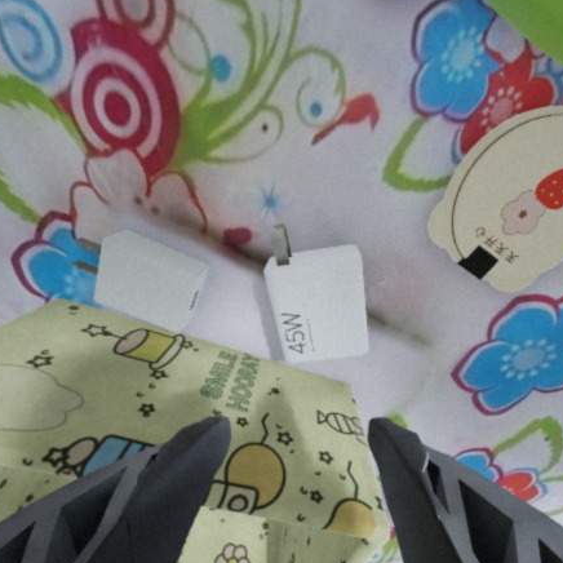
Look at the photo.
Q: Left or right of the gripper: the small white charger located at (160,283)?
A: left
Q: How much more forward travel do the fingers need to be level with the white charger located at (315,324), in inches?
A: 2.9
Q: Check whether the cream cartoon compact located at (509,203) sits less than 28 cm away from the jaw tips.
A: Yes
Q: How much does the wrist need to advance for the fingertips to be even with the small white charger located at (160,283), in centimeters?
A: 7.6
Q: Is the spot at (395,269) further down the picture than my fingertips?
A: No
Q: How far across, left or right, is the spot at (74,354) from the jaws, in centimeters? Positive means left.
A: +11.0
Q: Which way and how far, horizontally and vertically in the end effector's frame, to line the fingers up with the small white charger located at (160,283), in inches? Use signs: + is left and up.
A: +2.8, +1.4
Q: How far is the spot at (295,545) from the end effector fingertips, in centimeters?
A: 16.3
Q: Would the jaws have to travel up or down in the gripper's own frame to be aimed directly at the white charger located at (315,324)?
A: up
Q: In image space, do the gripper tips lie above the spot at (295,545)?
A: Yes
